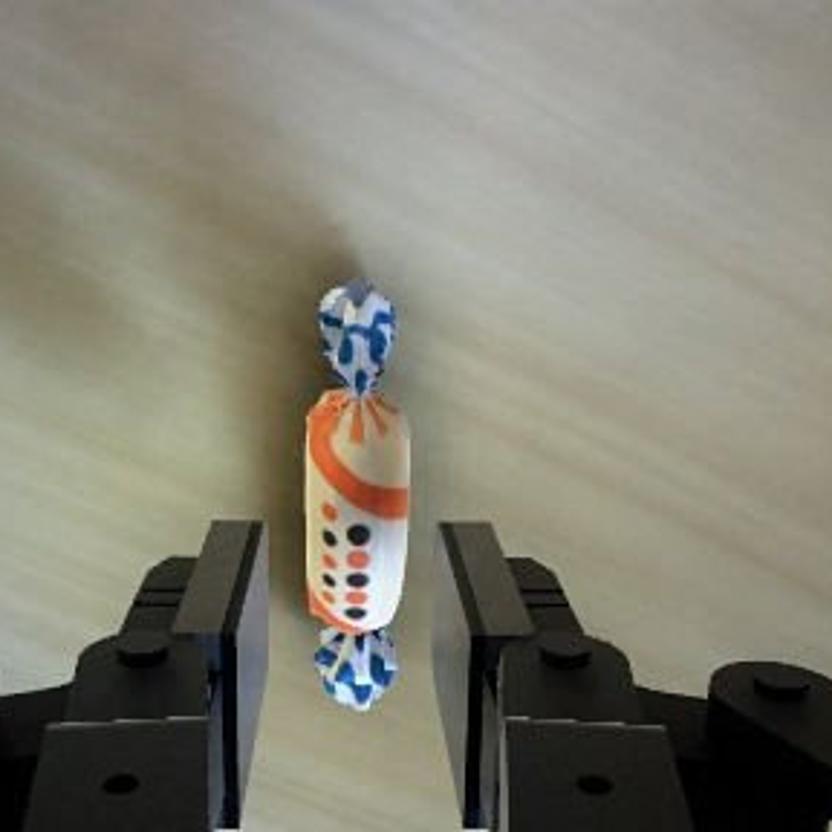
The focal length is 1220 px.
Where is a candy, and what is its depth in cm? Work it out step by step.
Location: (351, 325)
Edge pixels: (306, 494), (410, 494)
Size in pixels = 410 − 306 = 104 px
Actual size ≈ 1.4 cm
Distance from the camera = focal length × actual size ÷ size in pixels = 1220 × 1.4 ÷ 104 = 16.4 cm
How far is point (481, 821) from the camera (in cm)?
12.7
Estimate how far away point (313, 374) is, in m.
0.17
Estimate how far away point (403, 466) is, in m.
0.16
